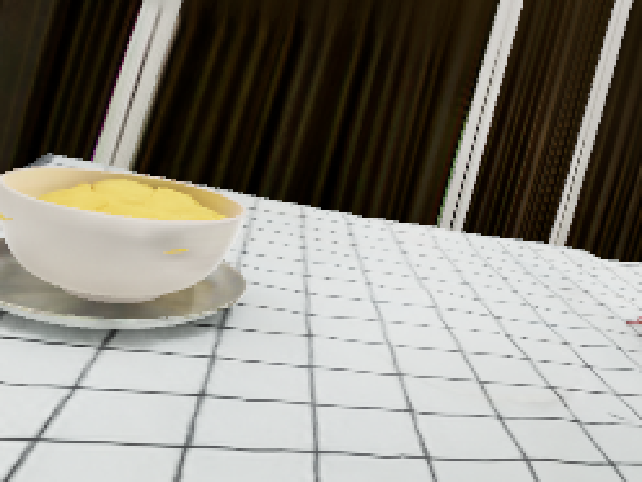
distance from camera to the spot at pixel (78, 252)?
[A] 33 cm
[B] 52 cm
A
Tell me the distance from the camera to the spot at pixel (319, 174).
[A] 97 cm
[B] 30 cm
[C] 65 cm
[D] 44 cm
A
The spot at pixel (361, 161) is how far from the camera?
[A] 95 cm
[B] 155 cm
A
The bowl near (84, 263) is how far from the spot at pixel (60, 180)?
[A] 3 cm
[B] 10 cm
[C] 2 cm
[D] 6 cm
B
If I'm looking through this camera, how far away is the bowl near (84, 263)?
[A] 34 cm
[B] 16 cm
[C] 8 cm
A
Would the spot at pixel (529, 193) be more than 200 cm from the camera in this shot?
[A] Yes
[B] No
B
